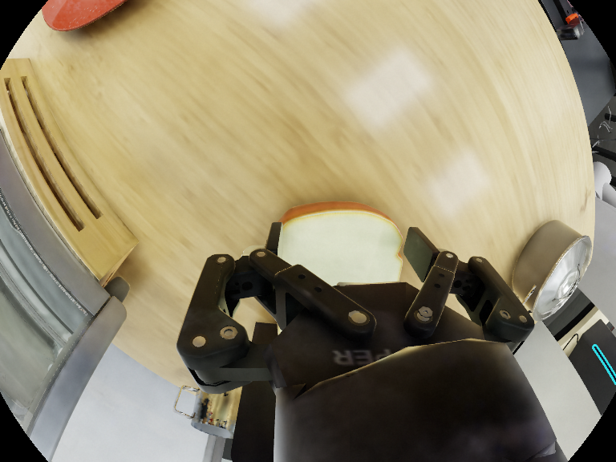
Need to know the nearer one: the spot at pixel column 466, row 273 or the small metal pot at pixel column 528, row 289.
The spot at pixel column 466, row 273.

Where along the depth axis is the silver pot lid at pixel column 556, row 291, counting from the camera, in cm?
16.0 cm.

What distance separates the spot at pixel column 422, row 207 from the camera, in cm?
18.1 cm.

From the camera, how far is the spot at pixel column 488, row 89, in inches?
5.2 in.

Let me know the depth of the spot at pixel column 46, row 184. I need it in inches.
4.3 in.

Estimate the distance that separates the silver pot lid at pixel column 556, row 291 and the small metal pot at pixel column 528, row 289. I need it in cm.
4.0 cm.

